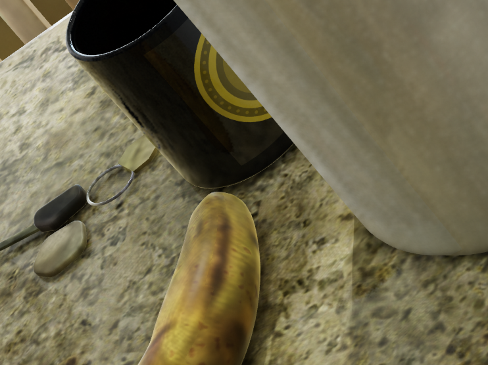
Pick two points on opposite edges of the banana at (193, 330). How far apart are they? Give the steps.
Real span ≈ 4.1 cm
Edge pixels: (159, 311), (243, 358)
Span in the image = √((243 − 159)² + (358 − 311)²) = 96 px
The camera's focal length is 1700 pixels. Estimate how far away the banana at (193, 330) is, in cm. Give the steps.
Depth = focal length × real span / span in the image = 1700 × 4.1 / 96 = 72.6 cm
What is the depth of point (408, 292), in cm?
69.7
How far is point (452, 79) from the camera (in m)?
0.624
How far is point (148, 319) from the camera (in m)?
0.799
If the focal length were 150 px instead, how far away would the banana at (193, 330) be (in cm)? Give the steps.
Depth = focal length × real span / span in the image = 150 × 4.1 / 96 = 6.4 cm
